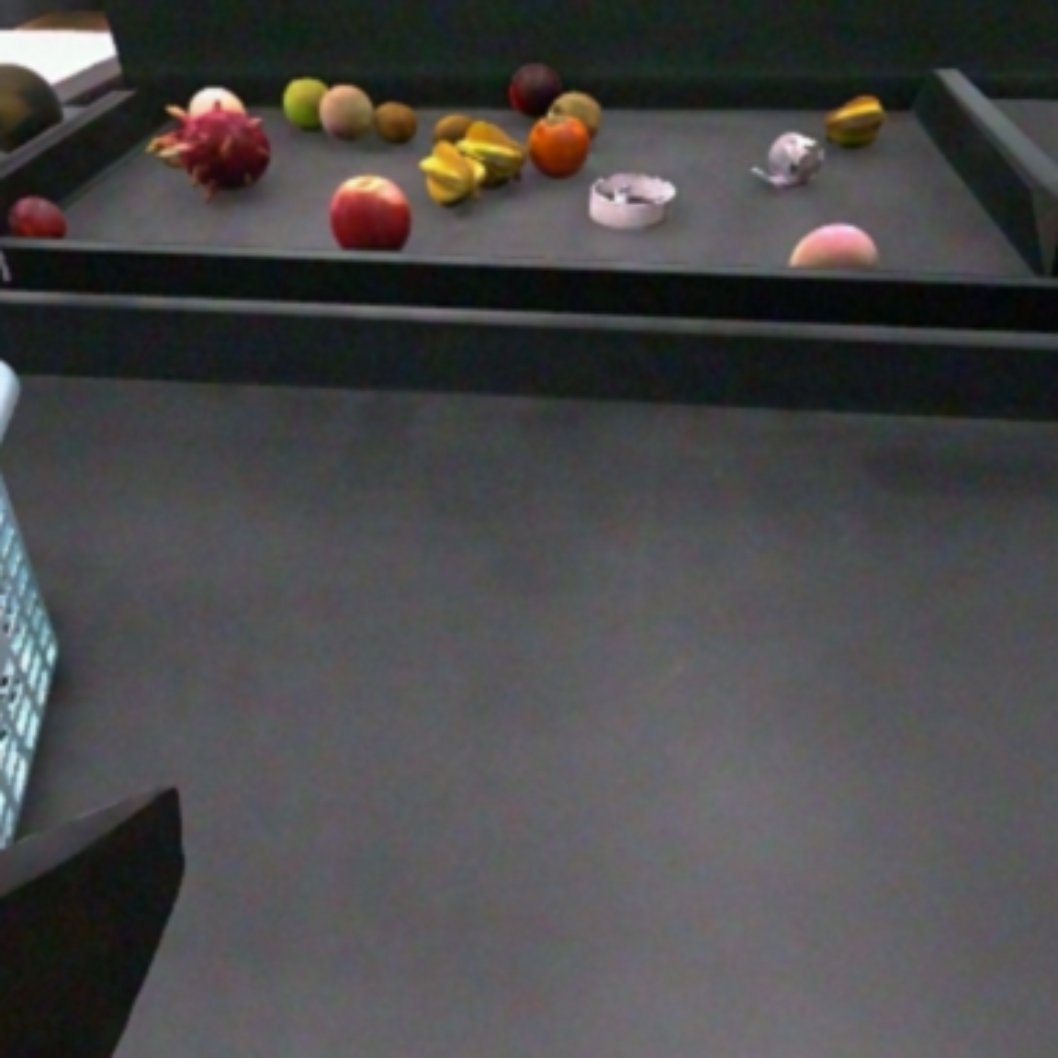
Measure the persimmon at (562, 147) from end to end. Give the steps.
Physical size ≈ 7.2 cm
Edge pixels: (529, 147), (589, 147)
Size in pixels = 589 − 529 = 60 px
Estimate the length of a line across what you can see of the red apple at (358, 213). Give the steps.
Physical size ≈ 7.6 cm
Edge pixels: (331, 213), (409, 213)
Size in pixels = 409 − 331 = 78 px
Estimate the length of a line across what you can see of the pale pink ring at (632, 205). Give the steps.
Physical size ≈ 9.0 cm
Edge pixels: (590, 202), (672, 202)
Size in pixels = 672 − 590 = 82 px
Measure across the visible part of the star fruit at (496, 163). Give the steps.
Physical size ≈ 8.3 cm
Edge pixels: (465, 140), (520, 180)
Size in pixels = √((520 − 465)² + (180 − 140)²) = 68 px
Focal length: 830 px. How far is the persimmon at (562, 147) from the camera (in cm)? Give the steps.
Distance = focal length × physical size ÷ size in pixels = 830 × 7.2 ÷ 60 = 99.6 cm
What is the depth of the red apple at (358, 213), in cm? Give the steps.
Distance = focal length × physical size ÷ size in pixels = 830 × 7.6 ÷ 78 = 80.9 cm
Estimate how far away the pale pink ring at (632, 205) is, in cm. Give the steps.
Distance = focal length × physical size ÷ size in pixels = 830 × 9.0 ÷ 82 = 91.1 cm
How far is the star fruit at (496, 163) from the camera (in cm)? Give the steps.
Distance = focal length × physical size ÷ size in pixels = 830 × 8.3 ÷ 68 = 101.3 cm
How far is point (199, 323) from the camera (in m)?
0.745
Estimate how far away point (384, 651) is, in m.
0.546
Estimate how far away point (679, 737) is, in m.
0.497
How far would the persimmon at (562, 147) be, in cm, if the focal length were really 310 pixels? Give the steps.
Distance = focal length × physical size ÷ size in pixels = 310 × 7.2 ÷ 60 = 37.2 cm
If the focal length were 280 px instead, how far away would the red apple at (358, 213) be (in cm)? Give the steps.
Distance = focal length × physical size ÷ size in pixels = 280 × 7.6 ÷ 78 = 27.3 cm
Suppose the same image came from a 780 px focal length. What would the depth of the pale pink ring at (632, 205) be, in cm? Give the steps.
Distance = focal length × physical size ÷ size in pixels = 780 × 9.0 ÷ 82 = 85.6 cm
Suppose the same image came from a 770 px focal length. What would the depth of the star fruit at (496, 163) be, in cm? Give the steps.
Distance = focal length × physical size ÷ size in pixels = 770 × 8.3 ÷ 68 = 94.0 cm
